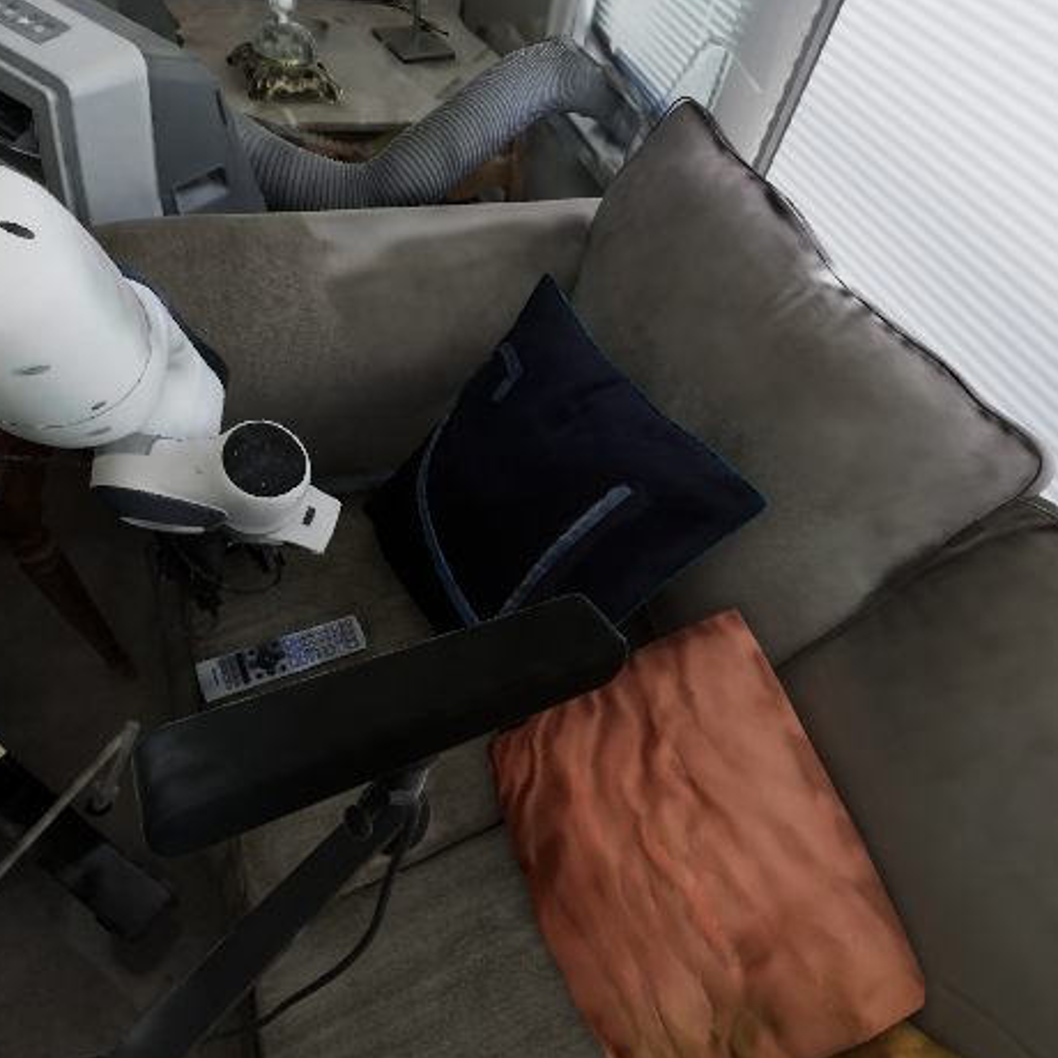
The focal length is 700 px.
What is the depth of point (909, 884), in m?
0.649
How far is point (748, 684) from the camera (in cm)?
74.3
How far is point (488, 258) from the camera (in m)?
0.997
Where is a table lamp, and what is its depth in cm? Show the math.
Position in the image: (286, 51)
Edge pixels: (241, 69), (312, 38)
Size in the image = √((312 - 241)² + (69 - 38)²) = 77 px
Real size ≈ 14.7 cm
Depth = focal length · real size / size in the image = 700 · 14.7 / 77 = 133.6 cm
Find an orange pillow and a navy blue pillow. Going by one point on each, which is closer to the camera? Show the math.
Orange pillow: at (645, 833), depth ≈ 68.8 cm
Navy blue pillow: at (580, 472), depth ≈ 75.8 cm
Compare the depths: 68.8 < 75.8
Closer: orange pillow
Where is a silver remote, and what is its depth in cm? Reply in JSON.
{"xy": [277, 656], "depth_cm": 84.0}
